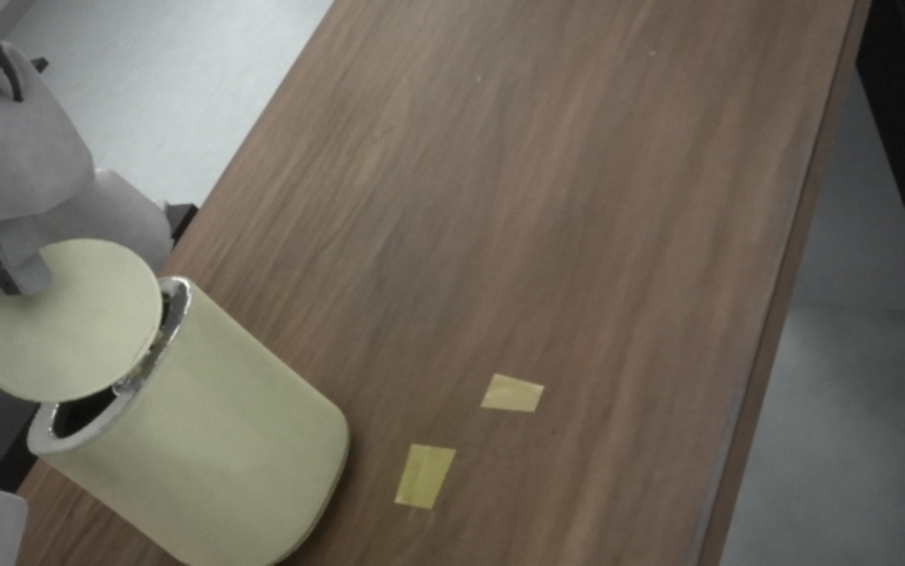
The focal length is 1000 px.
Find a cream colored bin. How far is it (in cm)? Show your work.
Position in the image: (179, 439)
Opposite edges: (93, 495), (227, 314)
Apparent size = √((227 − 93)² + (495 − 314)²) = 225 px
True size ≈ 13.1 cm
Distance from the camera = focal length × true size ÷ apparent size = 1000 × 13.1 ÷ 225 = 58.2 cm
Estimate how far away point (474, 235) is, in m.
0.721
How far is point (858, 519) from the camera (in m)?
1.223
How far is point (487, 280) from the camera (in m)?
0.683
